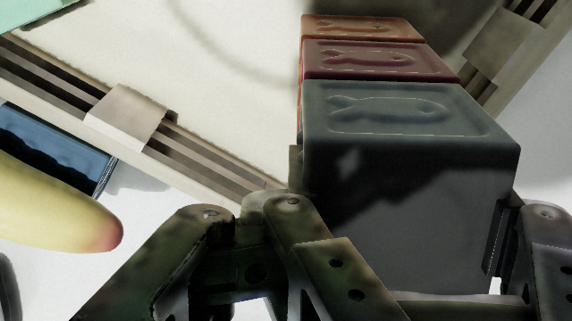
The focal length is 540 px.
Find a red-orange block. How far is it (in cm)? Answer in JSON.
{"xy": [374, 29], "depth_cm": 24.4}
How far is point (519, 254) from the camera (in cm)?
11.6
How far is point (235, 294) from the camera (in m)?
0.12
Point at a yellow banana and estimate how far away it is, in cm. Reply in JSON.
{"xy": [64, 222], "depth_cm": 23.9}
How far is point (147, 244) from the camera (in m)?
0.11
